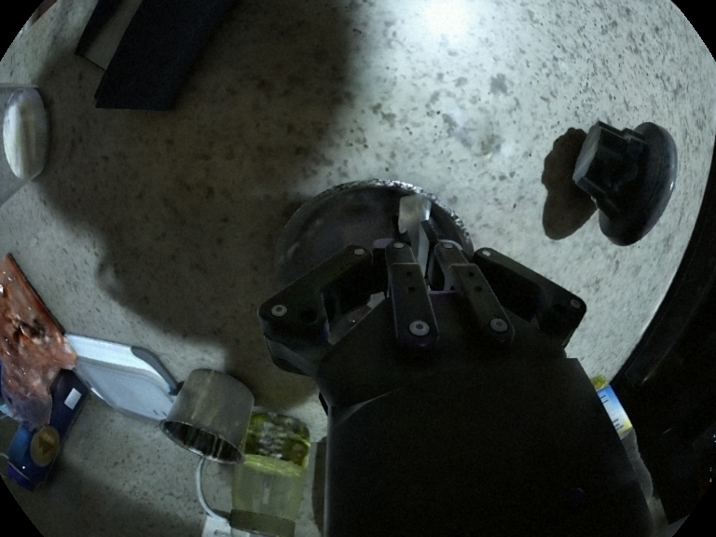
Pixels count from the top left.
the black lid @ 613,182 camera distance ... 4.6 inches
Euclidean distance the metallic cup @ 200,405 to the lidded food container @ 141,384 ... 6.7 inches
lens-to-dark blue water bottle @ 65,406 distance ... 11.3 inches
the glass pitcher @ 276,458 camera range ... 10.6 inches
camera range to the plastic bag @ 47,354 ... 9.5 inches
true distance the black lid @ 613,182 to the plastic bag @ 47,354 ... 27.2 inches
